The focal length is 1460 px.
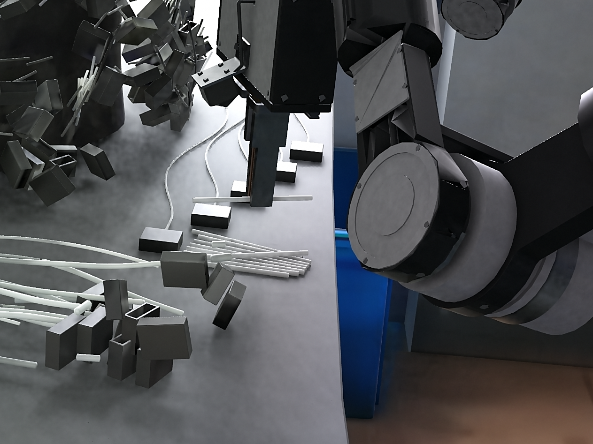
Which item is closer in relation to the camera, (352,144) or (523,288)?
(523,288)

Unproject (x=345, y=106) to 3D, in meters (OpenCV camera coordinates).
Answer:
(0.089, -0.211, 2.677)

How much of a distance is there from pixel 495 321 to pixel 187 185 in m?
1.515

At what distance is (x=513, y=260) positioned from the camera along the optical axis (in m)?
0.803

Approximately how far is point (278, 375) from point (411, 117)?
208mm

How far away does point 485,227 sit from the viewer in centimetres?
79.3

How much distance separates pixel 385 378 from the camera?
8.452 ft

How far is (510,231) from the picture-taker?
804 millimetres

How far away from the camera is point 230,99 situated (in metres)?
1.037

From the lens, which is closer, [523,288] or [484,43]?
[523,288]

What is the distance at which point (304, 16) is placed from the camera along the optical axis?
3.155ft

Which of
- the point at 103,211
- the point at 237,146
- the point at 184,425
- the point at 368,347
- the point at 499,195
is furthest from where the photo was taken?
the point at 368,347

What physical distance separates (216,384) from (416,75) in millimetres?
232

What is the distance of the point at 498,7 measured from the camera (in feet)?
5.444

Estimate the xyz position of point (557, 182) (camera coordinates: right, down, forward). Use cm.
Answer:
(14.1, -2.1, 79.2)

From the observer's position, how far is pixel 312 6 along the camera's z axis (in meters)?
0.961

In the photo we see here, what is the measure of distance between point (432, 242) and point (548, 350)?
1957 mm
